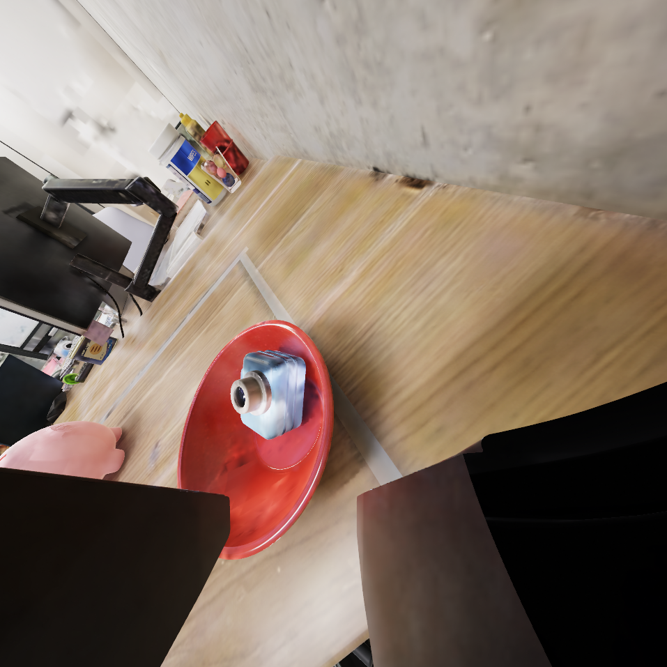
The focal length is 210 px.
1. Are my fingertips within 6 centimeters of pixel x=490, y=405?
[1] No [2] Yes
[1]
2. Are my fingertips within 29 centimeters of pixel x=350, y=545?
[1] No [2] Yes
[2]
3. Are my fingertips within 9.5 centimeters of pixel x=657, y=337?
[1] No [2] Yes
[1]
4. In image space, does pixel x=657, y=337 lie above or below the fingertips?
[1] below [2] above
[2]
